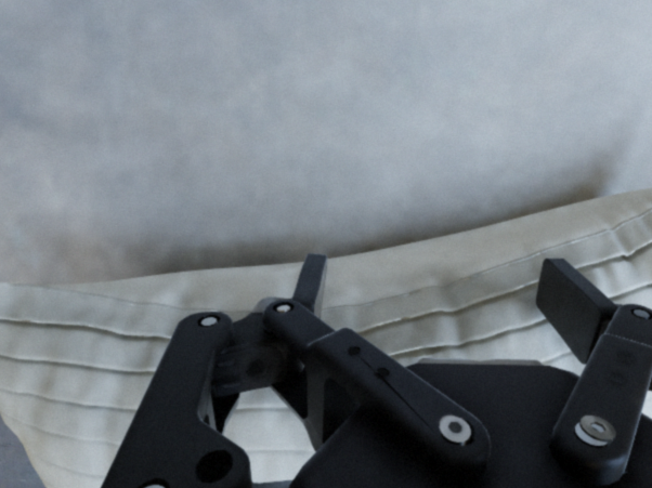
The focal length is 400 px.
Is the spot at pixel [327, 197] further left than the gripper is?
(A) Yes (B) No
(A) Yes

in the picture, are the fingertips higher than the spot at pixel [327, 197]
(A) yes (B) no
(B) no

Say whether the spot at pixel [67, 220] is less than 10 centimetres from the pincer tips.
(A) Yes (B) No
(B) No

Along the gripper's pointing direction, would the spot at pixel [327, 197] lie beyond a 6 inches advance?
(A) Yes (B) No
(B) No

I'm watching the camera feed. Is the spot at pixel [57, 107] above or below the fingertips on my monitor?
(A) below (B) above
(B) above

